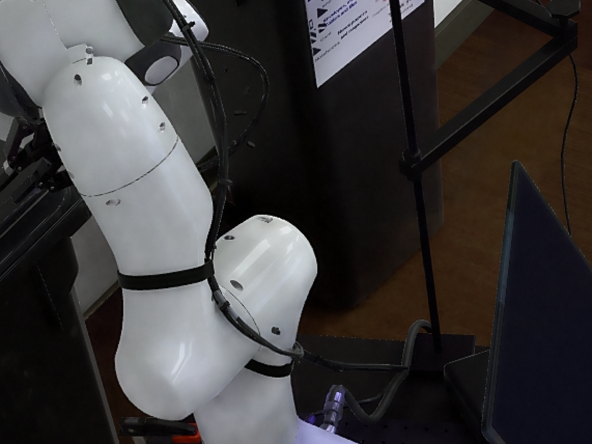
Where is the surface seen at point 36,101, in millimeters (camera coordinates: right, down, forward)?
(-247, -115, 1284)

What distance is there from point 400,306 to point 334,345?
109.5cm

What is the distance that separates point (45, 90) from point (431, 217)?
1.826 m

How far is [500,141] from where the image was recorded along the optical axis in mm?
3248

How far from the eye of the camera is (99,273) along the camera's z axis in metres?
3.031

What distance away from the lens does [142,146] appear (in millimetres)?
1248

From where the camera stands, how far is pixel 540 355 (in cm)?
139.5

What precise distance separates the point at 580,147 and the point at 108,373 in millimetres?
1208

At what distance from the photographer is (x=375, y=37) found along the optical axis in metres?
2.548

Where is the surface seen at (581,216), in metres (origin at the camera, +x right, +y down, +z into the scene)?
(0.629, -0.013, 3.036)

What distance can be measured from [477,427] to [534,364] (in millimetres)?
301

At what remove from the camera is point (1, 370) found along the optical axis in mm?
2023

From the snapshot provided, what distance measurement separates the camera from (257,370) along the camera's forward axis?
1425 mm

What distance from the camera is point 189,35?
126.7cm

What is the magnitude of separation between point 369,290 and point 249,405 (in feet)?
5.030

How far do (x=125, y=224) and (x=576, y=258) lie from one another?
560 millimetres

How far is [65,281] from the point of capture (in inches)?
82.07

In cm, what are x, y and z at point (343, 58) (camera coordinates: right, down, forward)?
(8.7, -30.0, 250.1)
